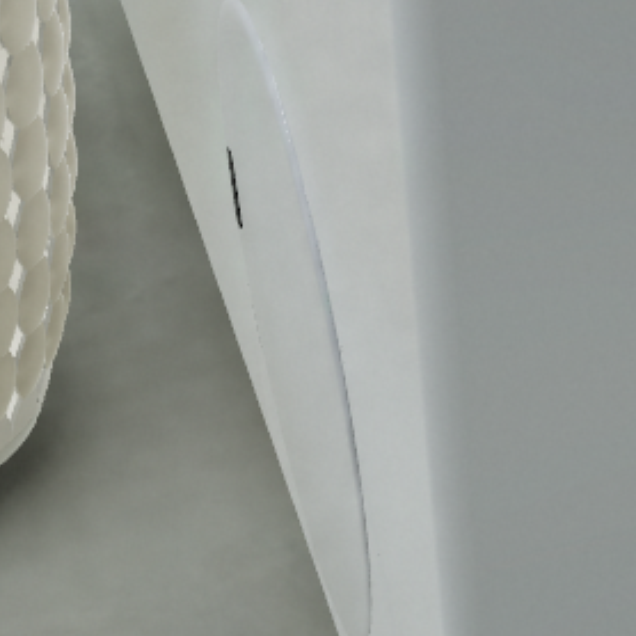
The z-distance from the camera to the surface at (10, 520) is 56 centimeters.
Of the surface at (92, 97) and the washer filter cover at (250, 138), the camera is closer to the washer filter cover at (250, 138).
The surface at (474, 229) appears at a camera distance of 31 centimeters.
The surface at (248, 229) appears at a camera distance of 47 centimeters.
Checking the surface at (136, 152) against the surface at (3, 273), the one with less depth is the surface at (3, 273).
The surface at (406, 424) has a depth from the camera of 34 centimeters.
